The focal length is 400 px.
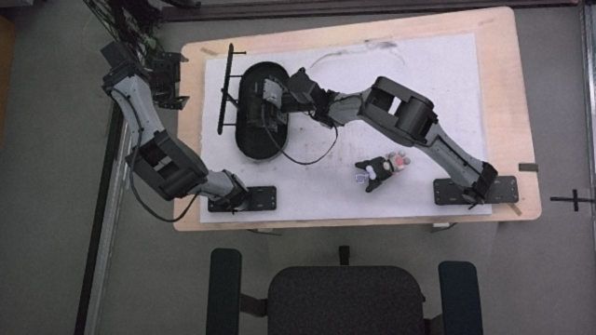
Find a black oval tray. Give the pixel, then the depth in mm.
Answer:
(248, 139), 1158 mm

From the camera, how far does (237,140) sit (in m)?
1.157

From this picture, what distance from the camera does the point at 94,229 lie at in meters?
1.833

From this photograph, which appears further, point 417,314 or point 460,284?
point 417,314

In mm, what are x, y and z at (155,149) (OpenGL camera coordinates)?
(-260, 33, -724)

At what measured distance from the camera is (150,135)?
711 millimetres

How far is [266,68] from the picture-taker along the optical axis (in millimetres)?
1194

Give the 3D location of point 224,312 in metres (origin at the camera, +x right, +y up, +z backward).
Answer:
(-0.186, -0.368, -1.013)

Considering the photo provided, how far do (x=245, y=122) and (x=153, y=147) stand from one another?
0.475m

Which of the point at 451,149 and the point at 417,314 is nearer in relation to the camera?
the point at 451,149

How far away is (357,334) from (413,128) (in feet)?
2.344

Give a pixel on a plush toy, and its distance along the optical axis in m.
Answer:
[386,167], 1.025 m

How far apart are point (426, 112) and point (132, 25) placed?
1767 mm

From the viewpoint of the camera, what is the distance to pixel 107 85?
805 mm

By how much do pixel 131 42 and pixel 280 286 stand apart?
1.410 meters

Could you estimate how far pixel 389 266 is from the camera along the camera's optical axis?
122.6 centimetres

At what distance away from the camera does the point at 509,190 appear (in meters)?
0.996

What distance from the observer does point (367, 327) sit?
1184 mm

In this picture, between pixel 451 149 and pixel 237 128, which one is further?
pixel 237 128
